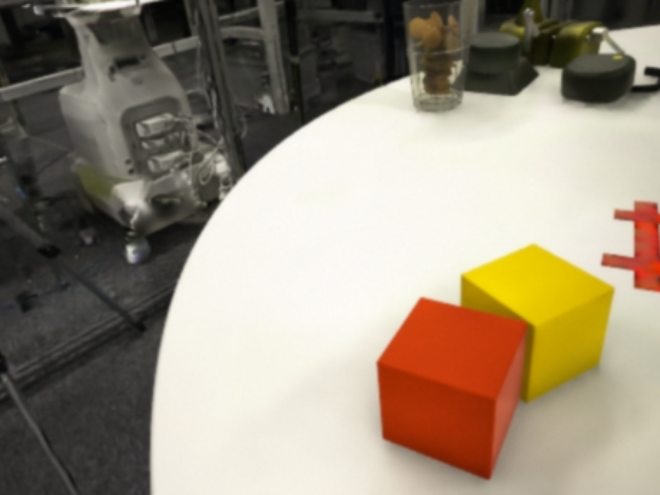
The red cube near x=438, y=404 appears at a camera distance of 22.4 cm.
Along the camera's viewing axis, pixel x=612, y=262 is 35.7 cm out.
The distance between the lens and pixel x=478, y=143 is 54.7 cm.
